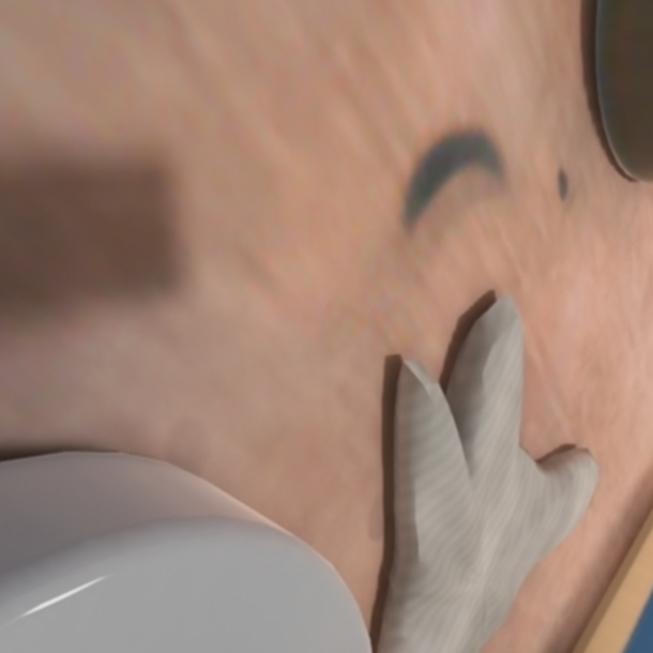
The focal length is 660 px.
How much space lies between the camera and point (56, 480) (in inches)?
3.81

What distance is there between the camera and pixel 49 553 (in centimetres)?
7.8

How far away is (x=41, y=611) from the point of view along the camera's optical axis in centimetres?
7.4

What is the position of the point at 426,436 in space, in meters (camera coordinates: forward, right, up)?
(0.165, 0.025, -0.028)

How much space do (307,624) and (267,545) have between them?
2.0 centimetres

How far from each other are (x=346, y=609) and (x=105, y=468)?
0.159 ft

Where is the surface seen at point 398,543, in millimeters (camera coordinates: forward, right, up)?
(178, 20, -59)

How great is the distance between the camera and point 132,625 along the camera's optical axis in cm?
8.3

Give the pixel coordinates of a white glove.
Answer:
(444, 484)

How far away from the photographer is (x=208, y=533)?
0.091 metres

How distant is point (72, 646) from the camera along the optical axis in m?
0.077

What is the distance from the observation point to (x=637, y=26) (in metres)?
0.193

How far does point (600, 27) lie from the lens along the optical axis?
0.201 m
